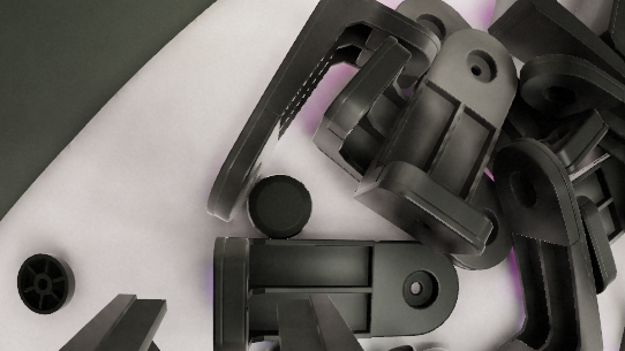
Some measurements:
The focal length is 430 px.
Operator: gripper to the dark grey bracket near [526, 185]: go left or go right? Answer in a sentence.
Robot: Relative to the end effector, the dark grey bracket near [526, 185] falls on the right.
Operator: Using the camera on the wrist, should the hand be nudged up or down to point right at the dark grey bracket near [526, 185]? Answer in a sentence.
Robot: To face the dark grey bracket near [526, 185] head-on, the arm should shift in its camera frame up.
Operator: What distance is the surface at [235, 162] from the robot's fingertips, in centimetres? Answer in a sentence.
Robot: The distance separating the surface at [235, 162] from the fingertips is 5.1 centimetres.
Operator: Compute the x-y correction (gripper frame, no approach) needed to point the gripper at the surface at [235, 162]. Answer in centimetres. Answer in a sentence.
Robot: The sideways and vertical offset from the gripper's axis to the surface at [235, 162] is 0.2 centimetres to the right and 4.0 centimetres up.
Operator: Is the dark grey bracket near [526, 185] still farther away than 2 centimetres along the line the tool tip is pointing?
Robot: Yes
